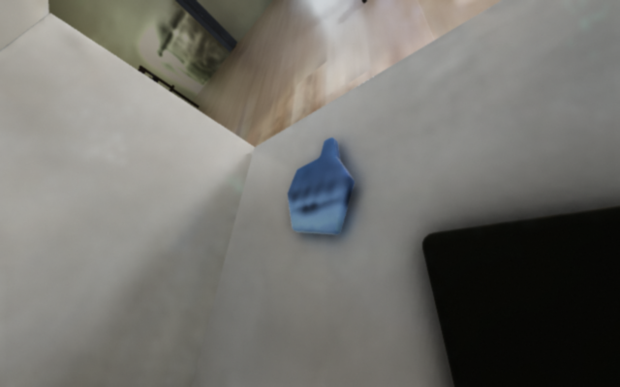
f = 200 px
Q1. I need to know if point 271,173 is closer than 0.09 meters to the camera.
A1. no

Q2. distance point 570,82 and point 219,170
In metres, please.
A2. 0.24 meters

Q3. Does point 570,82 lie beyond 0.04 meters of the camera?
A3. yes

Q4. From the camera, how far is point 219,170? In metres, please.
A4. 0.21 meters

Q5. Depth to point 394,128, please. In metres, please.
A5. 0.13 meters

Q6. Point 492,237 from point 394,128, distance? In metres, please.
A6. 0.08 meters

